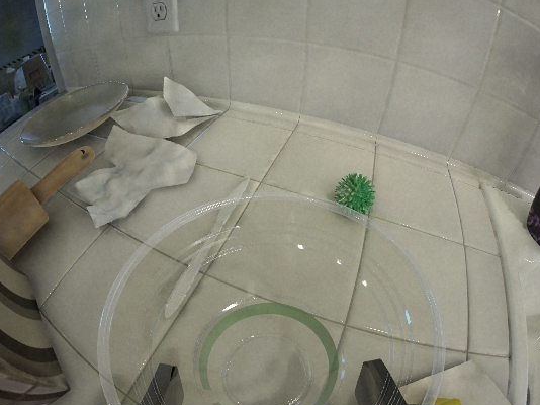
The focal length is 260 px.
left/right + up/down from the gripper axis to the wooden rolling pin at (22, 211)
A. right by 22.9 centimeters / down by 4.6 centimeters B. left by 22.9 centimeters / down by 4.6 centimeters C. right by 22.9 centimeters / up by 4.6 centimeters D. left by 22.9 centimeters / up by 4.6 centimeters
D
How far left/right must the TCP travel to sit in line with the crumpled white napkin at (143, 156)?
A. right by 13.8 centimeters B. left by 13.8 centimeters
B
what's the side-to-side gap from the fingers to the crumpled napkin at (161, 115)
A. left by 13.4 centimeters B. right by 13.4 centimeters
A
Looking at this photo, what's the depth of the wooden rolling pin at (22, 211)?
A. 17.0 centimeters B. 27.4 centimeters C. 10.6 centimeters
A
